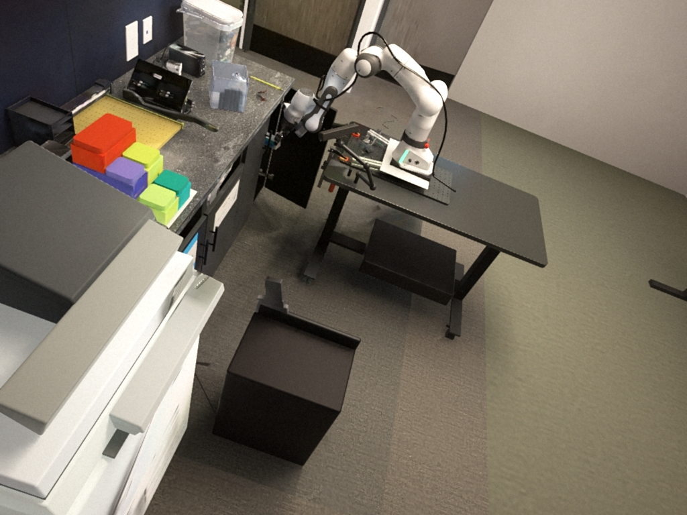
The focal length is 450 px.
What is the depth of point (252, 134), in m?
1.987
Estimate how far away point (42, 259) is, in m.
0.866
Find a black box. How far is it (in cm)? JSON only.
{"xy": [198, 64], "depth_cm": 209.7}
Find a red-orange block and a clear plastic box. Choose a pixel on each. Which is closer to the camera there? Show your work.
Red-orange block: at (92, 139), depth ≈ 132.8 cm
Clear plastic box: at (219, 94), depth ≈ 197.1 cm
Depths: 132.8 < 197.1
Closer: red-orange block
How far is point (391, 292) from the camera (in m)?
2.790
